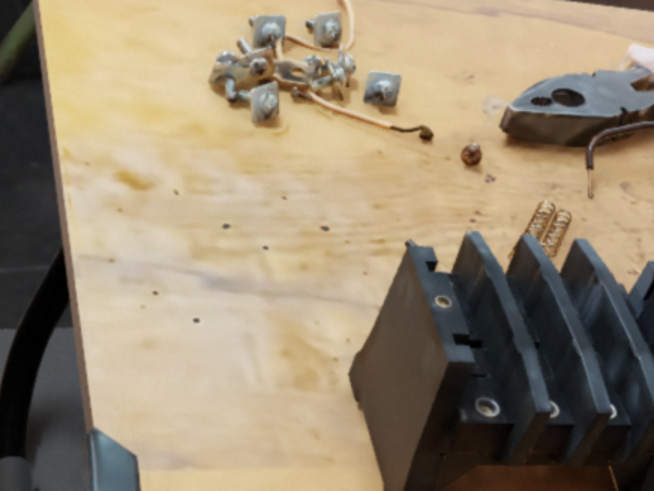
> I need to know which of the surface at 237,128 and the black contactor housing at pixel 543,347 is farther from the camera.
surface at 237,128
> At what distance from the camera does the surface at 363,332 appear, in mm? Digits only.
426
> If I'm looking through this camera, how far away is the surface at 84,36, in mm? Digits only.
512
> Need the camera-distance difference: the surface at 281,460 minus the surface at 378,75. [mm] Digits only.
-142
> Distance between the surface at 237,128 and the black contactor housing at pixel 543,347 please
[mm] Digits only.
165
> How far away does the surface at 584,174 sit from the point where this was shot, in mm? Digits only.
526
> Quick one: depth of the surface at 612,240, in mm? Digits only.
498
